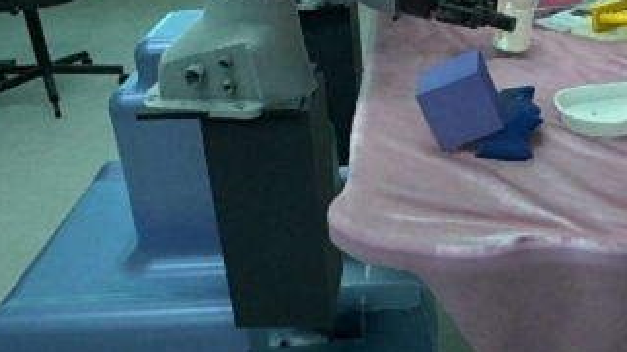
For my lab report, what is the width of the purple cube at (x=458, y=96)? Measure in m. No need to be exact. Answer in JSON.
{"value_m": 0.08}
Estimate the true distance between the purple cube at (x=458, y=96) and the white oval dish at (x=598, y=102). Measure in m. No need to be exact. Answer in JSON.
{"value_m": 0.21}
